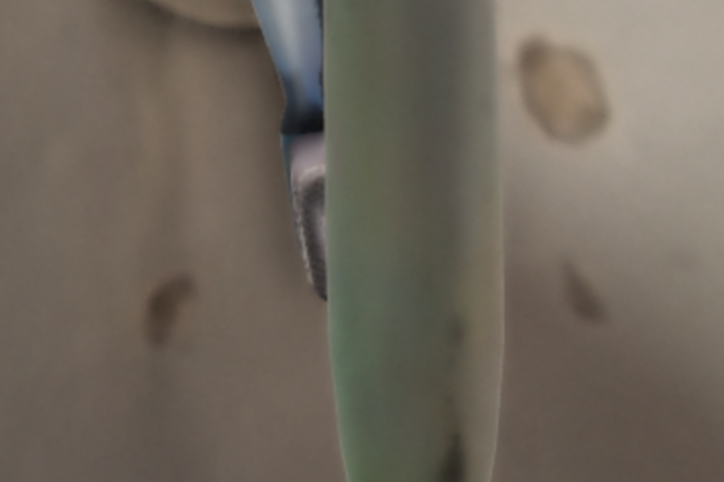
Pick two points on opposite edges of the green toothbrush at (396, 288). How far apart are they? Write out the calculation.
Real span: about 1.3 cm
Edge pixels: (327, 289), (504, 287)
Span in the image = sqrt((504 - 327)^2 + (289 - 287)^2) = 177 px
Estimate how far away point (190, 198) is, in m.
0.224
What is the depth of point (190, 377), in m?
0.233
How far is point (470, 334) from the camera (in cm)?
7.9
